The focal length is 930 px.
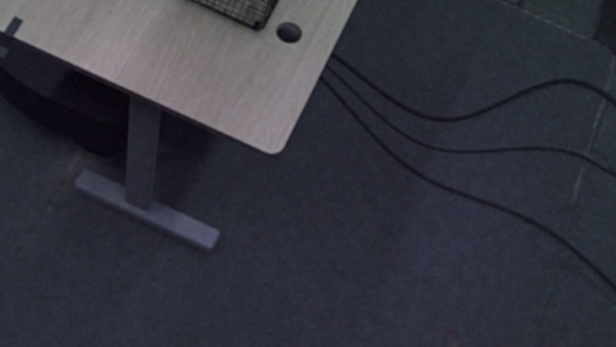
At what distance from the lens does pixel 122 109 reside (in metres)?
1.972

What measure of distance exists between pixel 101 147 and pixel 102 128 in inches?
3.31

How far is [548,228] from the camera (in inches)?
91.77

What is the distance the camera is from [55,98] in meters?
1.958

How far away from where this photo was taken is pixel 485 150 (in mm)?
2414

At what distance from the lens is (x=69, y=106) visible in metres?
1.957

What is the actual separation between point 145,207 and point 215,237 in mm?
173

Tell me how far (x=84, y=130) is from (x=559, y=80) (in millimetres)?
1301

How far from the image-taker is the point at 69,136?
2.051 metres

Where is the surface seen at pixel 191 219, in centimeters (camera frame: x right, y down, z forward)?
(-26.6, 10.6, 211.1)

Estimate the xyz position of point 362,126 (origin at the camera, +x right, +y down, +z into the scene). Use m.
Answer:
(0.138, -0.120, 2.382)

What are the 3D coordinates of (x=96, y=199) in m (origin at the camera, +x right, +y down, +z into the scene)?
(-0.486, 0.059, 2.112)

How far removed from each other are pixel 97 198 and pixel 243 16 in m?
0.652

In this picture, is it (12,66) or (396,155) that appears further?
(396,155)

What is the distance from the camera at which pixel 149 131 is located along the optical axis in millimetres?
1792

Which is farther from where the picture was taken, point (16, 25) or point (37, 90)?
point (37, 90)

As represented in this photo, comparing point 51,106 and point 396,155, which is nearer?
point 51,106

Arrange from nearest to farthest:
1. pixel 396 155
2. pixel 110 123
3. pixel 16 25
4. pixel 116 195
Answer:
pixel 16 25, pixel 110 123, pixel 116 195, pixel 396 155

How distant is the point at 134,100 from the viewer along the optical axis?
5.640ft

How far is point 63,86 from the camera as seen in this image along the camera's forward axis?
197.1 centimetres

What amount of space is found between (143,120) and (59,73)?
1.093 feet

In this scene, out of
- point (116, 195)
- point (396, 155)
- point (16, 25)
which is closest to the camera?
point (16, 25)

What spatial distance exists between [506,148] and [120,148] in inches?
39.38
